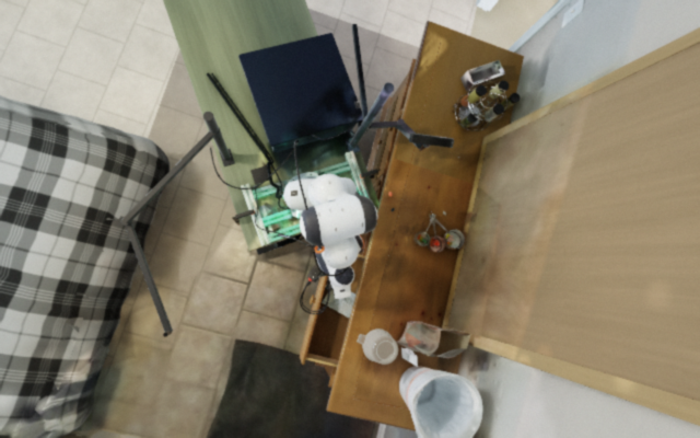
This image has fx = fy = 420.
What depth would a depth sensor at the camera report for the crumpled bag at pixel (451, 341)?
(A) 1.6 meters
(B) 2.8 meters
A
What depth would a depth sensor at the camera report for the plastic measuring jug at pixel (383, 347)?
(A) 3.1 meters
(B) 1.6 meters
(C) 0.8 meters
B
What depth would a depth sensor at the camera report for the wire spice rack at pixel (466, 112)?
(A) 0.9 meters
(B) 1.9 meters
B
What depth would a depth sensor at the camera report for the plastic bin at pixel (404, 378)?
(A) 1.7 meters
(B) 3.3 meters
(C) 0.4 meters
(D) 0.9 meters
A
What depth would a depth sensor at the camera report for the dark square slab at pixel (289, 103)?
(A) 1.0 meters
(B) 1.7 meters
B
What depth would a depth sensor at the camera report for pixel (685, 71)?
(A) 2.5 meters
(B) 1.6 meters
(C) 1.0 meters
C
Tell me the distance from the viewpoint to pixel (221, 189).
(A) 2.6 meters
(B) 3.6 meters
A
